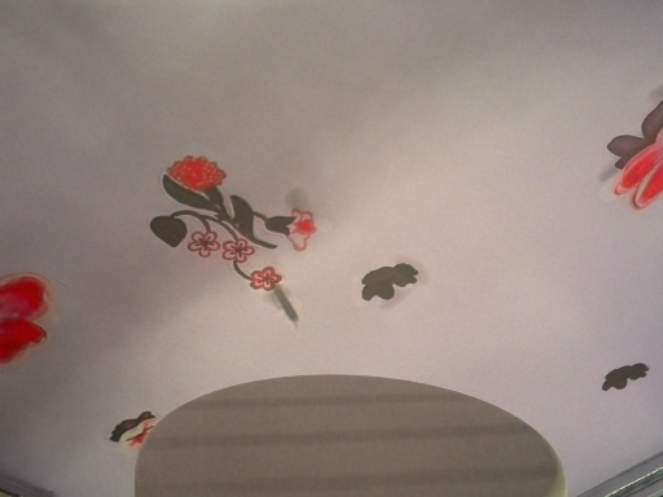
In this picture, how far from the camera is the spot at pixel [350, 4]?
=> The camera is 40.8 centimetres from the spot at pixel [350, 4].
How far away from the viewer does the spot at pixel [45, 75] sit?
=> Maybe 40.1 centimetres.
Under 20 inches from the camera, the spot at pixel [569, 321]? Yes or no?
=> No
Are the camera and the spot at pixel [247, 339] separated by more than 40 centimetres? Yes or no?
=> Yes
